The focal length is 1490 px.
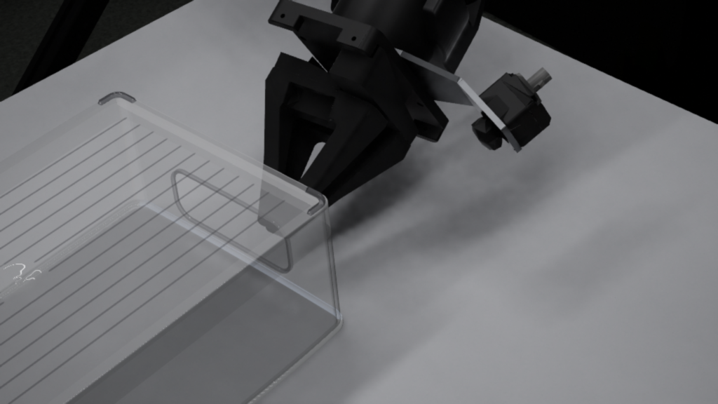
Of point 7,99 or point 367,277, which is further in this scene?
point 7,99

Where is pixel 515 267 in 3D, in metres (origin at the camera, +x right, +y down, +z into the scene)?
(0.080, 0.034, 0.763)

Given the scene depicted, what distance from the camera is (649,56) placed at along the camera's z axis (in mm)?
1949

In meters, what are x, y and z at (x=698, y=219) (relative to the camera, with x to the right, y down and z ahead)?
(0.179, 0.009, 0.783)

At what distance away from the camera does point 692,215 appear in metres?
0.785

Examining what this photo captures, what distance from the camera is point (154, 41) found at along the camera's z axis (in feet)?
3.124

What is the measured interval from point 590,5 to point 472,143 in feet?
3.924

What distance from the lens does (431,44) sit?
2.496 feet

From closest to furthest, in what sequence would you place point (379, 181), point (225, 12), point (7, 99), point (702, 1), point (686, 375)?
point (686, 375) → point (379, 181) → point (7, 99) → point (225, 12) → point (702, 1)

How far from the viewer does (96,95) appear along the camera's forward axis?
909 millimetres

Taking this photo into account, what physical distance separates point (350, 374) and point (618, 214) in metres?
0.178

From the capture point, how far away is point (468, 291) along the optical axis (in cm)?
75.2

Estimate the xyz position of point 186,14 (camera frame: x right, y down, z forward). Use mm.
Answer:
(-113, -123, 975)

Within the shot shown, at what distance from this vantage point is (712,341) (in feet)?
2.337

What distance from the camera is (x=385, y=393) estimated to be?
70.1 centimetres

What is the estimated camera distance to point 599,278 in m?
0.753

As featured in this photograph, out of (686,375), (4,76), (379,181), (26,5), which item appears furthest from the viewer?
(26,5)

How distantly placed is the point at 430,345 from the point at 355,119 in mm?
116

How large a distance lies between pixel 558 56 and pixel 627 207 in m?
0.150

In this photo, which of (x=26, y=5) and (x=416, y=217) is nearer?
(x=416, y=217)

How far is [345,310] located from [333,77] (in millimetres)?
117

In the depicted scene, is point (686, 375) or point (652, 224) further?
point (652, 224)

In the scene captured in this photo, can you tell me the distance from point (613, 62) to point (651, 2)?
119 mm
